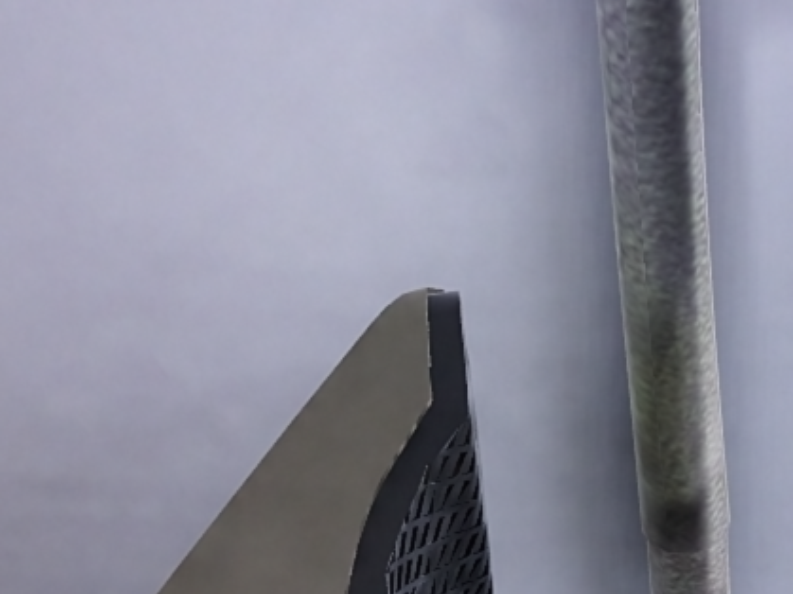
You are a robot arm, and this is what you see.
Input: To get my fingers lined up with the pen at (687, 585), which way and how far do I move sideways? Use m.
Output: 0.005 m right.
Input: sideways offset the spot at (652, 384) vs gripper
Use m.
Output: 0.001 m right.
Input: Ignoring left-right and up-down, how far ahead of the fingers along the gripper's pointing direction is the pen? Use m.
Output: 0.013 m.
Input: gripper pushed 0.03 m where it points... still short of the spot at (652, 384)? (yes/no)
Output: No.
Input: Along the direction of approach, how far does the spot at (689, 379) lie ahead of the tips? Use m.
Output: 0.019 m.
